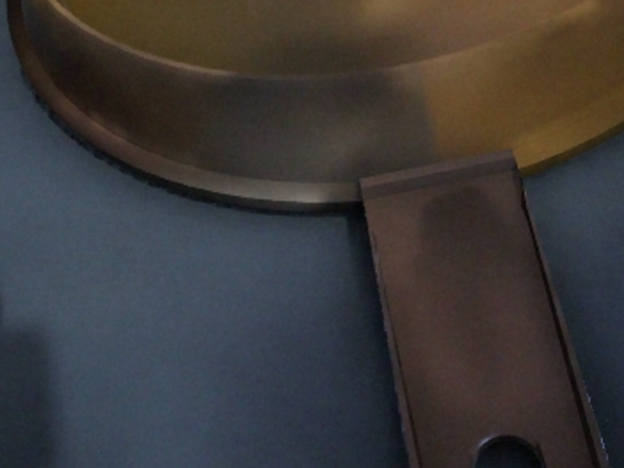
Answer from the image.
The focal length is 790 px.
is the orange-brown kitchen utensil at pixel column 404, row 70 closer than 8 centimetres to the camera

No

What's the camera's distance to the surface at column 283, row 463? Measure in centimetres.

Around 12.6 centimetres

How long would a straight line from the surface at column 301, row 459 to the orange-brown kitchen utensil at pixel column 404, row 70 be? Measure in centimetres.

Around 6.6 centimetres

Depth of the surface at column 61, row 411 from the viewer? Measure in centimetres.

Around 13.9 centimetres

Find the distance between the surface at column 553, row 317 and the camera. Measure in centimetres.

Around 12.2 centimetres

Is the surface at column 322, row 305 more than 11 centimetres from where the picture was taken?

Yes

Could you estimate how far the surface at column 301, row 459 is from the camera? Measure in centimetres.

Around 12.5 centimetres

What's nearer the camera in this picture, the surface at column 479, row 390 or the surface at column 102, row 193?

The surface at column 479, row 390

